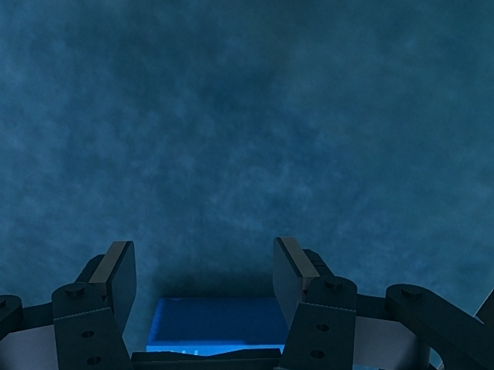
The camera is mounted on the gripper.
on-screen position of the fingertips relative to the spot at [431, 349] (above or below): Above
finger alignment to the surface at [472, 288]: Right by 6.8 inches / down by 2.4 inches
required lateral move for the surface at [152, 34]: Left
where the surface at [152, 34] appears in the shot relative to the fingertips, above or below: Above
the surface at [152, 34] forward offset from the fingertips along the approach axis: 3.3 inches
